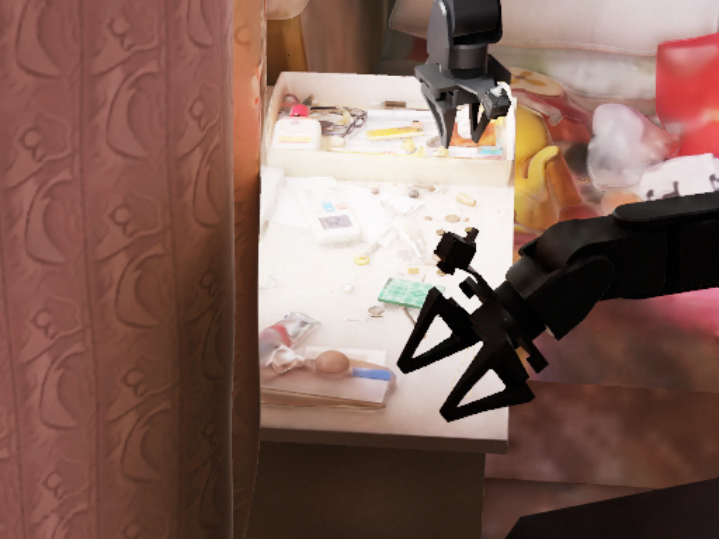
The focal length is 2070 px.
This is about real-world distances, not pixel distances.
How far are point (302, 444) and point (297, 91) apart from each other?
741 millimetres

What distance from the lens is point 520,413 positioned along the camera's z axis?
3.17m

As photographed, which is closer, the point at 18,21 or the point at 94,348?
the point at 18,21

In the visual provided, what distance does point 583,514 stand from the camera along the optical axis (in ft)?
9.01

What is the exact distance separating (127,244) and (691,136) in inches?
71.43

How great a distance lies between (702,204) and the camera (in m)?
1.86

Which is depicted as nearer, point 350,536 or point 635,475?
point 350,536

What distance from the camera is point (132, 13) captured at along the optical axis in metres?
1.52

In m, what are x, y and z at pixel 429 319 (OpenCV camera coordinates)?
(0.063, 0.045, 1.874)

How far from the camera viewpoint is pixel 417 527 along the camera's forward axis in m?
2.21

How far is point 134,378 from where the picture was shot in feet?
5.57

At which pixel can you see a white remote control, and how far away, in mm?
[325, 193], 2534 mm

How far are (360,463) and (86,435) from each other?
52.7cm

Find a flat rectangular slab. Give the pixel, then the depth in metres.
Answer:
(364,383), 2.200 metres

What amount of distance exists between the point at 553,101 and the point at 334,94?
22.26 inches

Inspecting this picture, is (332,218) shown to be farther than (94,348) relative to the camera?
Yes

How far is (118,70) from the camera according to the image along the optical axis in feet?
5.07

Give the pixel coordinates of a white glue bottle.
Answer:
(311, 135)

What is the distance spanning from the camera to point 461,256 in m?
1.79

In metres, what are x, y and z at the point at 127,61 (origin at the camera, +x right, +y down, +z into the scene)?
(-0.173, -0.155, 1.542)
